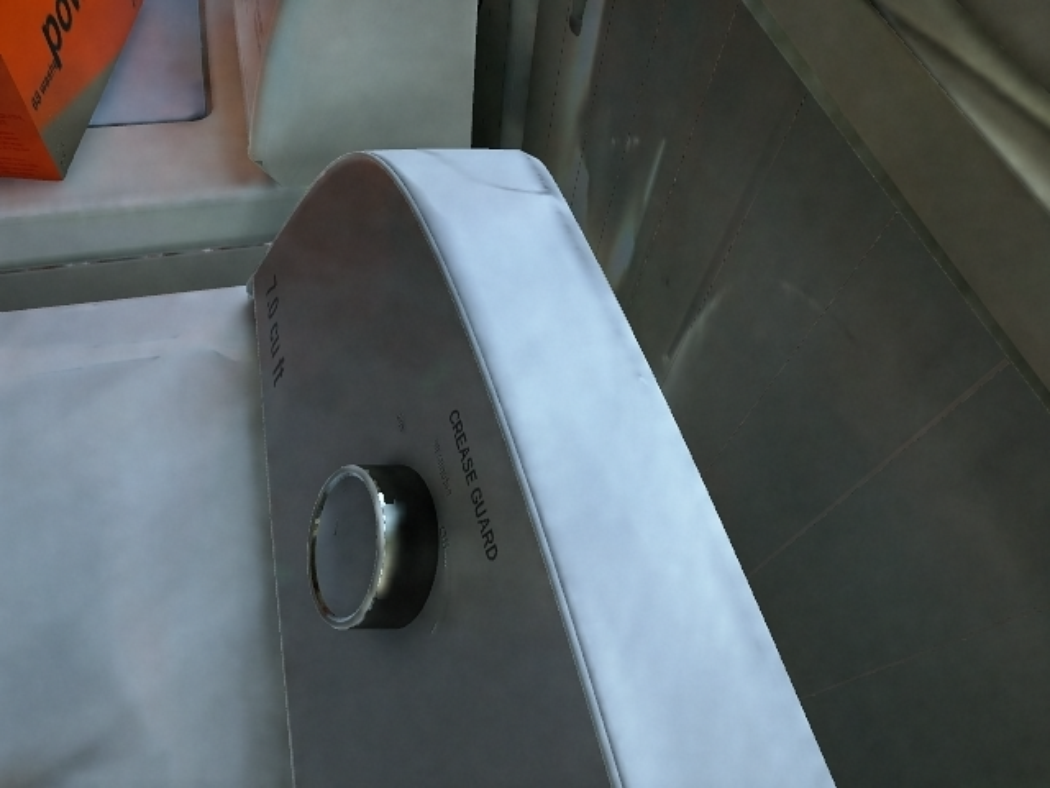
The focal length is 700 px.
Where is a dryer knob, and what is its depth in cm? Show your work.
Position in the image: (361, 509)
Edges: (373, 465), (373, 628)
Size in pixels = 628 - 465 = 163 px
True size: about 4.9 cm
Distance from the camera = focal length * true size / size in pixels = 700 * 4.9 / 163 = 21.0 cm
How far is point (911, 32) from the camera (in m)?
0.305
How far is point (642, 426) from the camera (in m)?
0.200
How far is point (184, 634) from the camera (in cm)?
30.6
